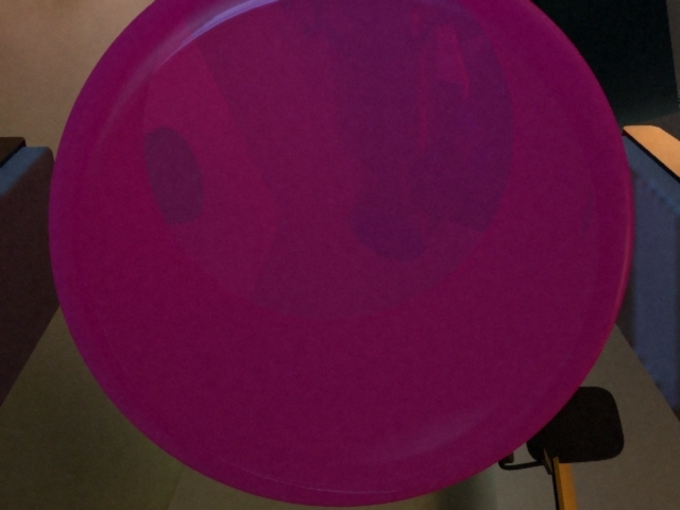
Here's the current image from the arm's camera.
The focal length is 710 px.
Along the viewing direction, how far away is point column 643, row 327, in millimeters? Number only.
73
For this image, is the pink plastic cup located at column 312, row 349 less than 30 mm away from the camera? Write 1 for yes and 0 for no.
0
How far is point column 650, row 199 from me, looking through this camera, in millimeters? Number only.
70
